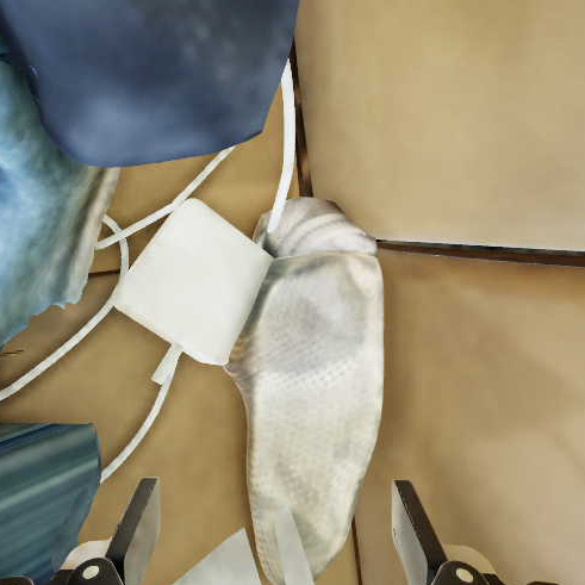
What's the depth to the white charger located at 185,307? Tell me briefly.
The white charger located at 185,307 sits 21.6 cm from the camera.
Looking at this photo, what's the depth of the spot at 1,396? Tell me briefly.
The distance from the camera to the spot at 1,396 is 19.8 cm.
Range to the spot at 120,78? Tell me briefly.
The distance between the lens and the spot at 120,78 is 8.7 cm.
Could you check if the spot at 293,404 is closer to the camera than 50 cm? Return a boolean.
true
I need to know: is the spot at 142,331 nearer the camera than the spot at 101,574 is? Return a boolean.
false
